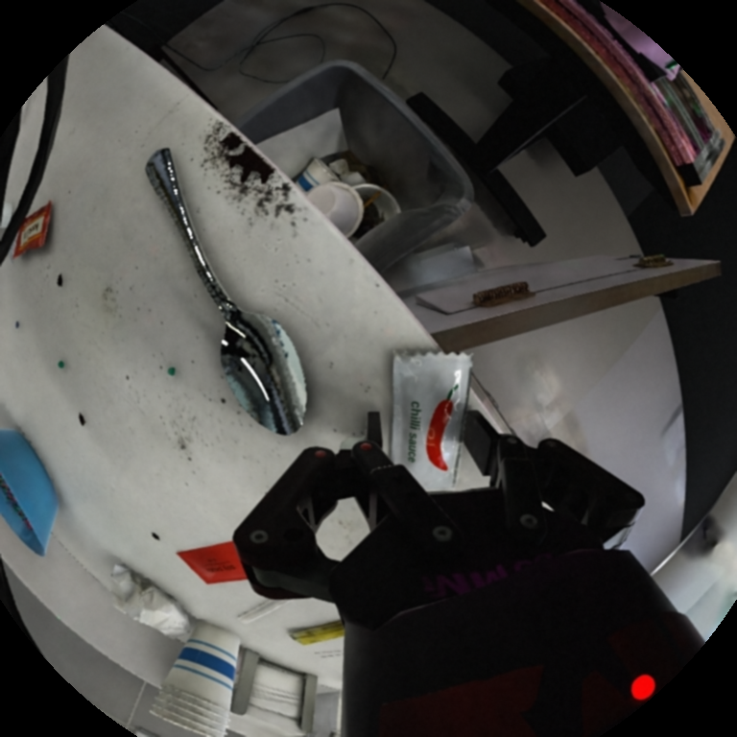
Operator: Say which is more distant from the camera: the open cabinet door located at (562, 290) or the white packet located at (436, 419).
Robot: the open cabinet door
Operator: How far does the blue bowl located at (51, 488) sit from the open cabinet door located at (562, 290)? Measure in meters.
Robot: approximately 0.576 m
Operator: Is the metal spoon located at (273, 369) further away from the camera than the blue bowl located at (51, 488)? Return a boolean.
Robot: false
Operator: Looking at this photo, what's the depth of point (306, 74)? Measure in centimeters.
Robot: approximately 34.0 cm
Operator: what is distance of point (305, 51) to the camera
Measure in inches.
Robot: approximately 27.5 in
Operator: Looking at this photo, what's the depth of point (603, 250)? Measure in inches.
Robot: approximately 36.5 in
